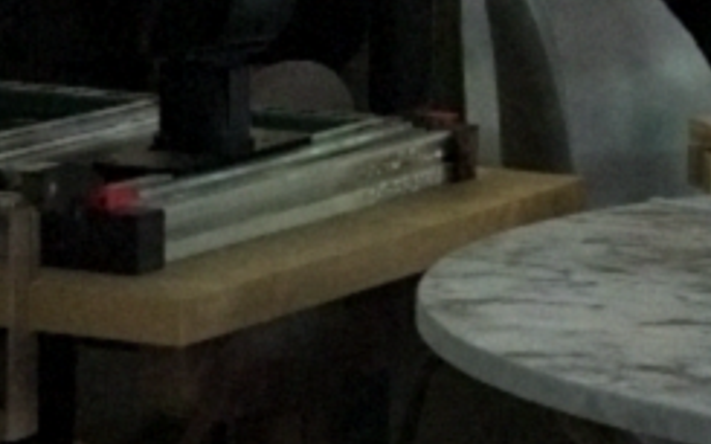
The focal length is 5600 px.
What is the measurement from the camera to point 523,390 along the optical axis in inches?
122.35

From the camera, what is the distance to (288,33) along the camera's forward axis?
494.7 centimetres

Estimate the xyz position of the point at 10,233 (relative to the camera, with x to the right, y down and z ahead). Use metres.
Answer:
(-0.216, 0.007, 3.501)

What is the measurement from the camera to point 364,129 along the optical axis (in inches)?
155.88

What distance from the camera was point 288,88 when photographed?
4.772 metres

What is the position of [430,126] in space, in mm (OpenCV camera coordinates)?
(54, -68, 3977)

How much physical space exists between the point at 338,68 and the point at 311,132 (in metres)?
0.978

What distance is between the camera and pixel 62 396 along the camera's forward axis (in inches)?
140.22

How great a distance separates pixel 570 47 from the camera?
478.9 centimetres

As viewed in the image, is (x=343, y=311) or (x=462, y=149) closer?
(x=343, y=311)

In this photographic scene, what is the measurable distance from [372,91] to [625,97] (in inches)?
34.88

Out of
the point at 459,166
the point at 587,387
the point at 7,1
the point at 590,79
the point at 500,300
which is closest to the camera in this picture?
the point at 587,387

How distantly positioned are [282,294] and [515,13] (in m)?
0.765

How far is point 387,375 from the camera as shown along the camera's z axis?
381.7 centimetres

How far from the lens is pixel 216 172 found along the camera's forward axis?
3723 mm

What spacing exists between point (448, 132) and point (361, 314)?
280mm

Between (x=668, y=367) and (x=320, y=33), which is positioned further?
(x=320, y=33)

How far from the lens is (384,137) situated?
154.47 inches

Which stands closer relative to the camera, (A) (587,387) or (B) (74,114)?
(A) (587,387)

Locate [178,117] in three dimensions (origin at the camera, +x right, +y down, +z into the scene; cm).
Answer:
(-11.9, -7.0, 377.6)

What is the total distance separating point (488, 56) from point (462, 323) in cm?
153.8

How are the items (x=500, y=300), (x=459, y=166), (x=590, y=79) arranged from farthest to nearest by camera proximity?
(x=590, y=79), (x=459, y=166), (x=500, y=300)

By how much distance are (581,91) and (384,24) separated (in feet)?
2.867
